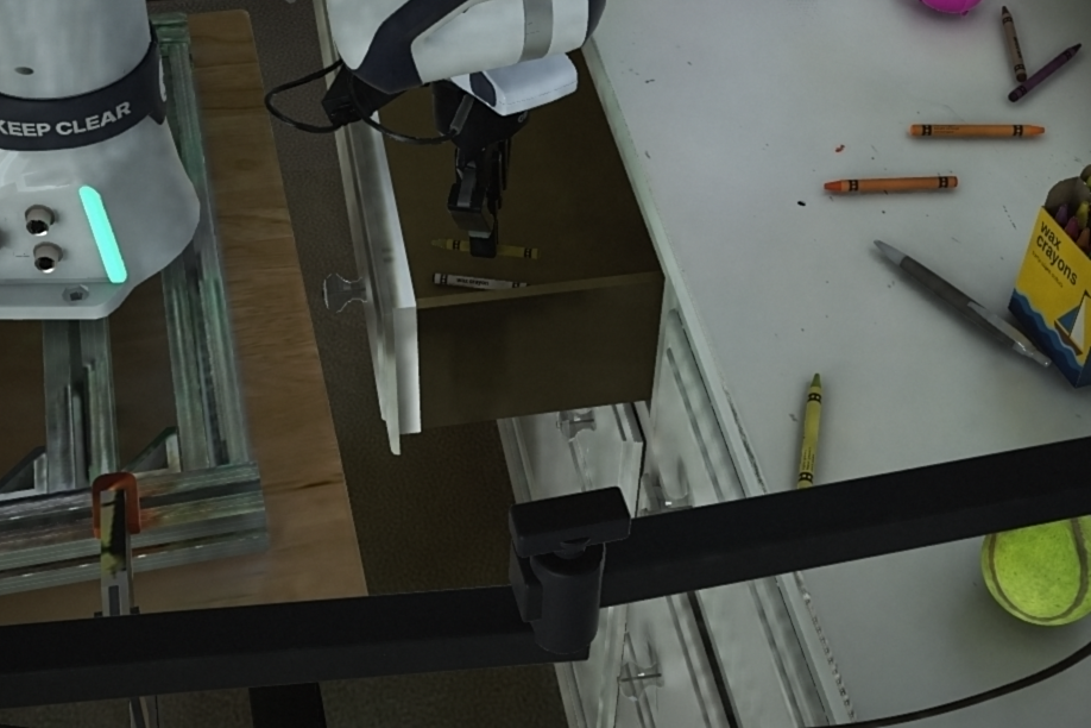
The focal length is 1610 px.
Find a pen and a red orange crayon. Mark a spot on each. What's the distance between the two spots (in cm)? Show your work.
Pen: at (915, 269), depth ≈ 100.8 cm
Red orange crayon: at (844, 186), depth ≈ 107.1 cm
Difference in the image plane ≈ 6.3 cm
Depth difference = 107.1 - 100.8 = 6.3 cm
Straight-line distance = √(difference in the image plane² + depth difference²) = √(6.3² + 6.3²) = 8.9 cm
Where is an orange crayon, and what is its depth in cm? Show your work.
Position in the image: (925, 131)
Edges: (910, 130), (1044, 130)
Apparent span = 1044 - 910 = 134 px
Physical span ≈ 9.4 cm
Distance = focal length × physical span / apparent span = 1610 × 9.4 / 134 = 112.9 cm
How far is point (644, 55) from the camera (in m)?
1.190
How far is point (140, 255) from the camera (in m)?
1.007
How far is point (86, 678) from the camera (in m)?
0.515
